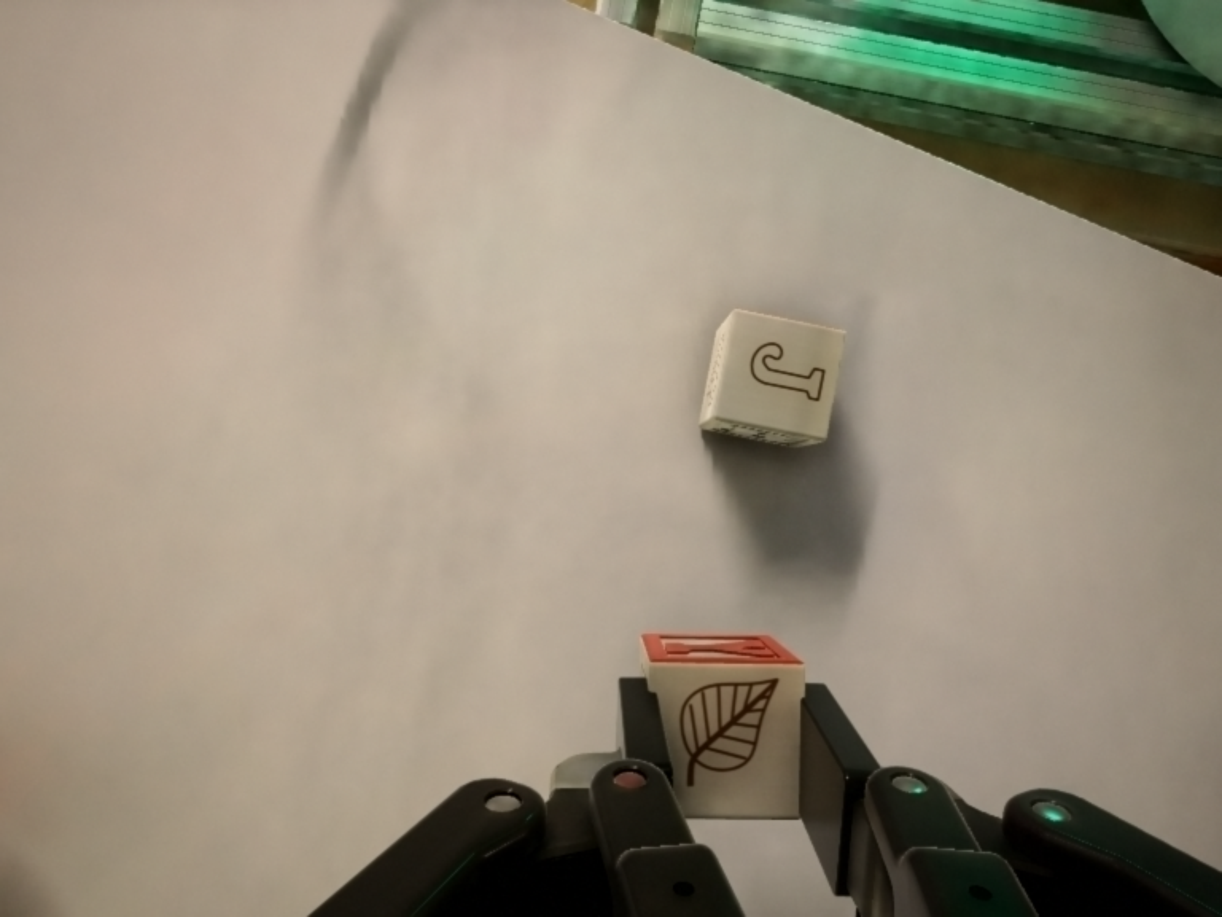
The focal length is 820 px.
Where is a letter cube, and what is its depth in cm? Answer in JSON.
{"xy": [783, 403], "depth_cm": 21.4}
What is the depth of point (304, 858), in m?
0.24
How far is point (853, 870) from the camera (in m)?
0.13
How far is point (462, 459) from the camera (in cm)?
24.2
